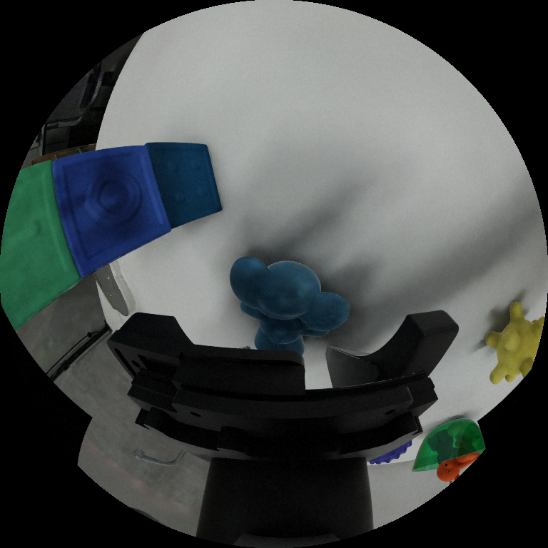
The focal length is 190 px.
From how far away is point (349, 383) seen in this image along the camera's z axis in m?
0.090

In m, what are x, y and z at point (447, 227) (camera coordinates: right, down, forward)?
(0.108, -0.029, 0.081)

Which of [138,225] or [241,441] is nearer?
[241,441]

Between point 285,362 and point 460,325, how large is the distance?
6.65 inches

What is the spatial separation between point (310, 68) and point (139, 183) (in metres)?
0.119

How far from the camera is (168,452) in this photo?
477mm

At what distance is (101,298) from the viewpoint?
43.4 centimetres

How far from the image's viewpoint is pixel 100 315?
70.7 cm

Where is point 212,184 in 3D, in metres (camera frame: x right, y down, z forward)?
(-0.044, -0.064, 0.121)

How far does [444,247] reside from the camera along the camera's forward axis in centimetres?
8.6

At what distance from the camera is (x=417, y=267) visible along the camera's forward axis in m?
0.100

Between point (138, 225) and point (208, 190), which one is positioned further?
point (208, 190)

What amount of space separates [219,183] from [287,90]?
82mm

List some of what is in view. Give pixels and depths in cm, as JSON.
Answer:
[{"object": "blue toy", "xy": [277, 298], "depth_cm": 10.1}, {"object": "dark blue block", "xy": [189, 178], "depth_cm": 10.1}]

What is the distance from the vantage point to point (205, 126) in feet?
0.342

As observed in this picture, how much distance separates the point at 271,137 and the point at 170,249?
0.146 meters

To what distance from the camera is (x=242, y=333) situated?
0.638 ft

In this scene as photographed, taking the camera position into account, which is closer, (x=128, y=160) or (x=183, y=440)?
(x=183, y=440)
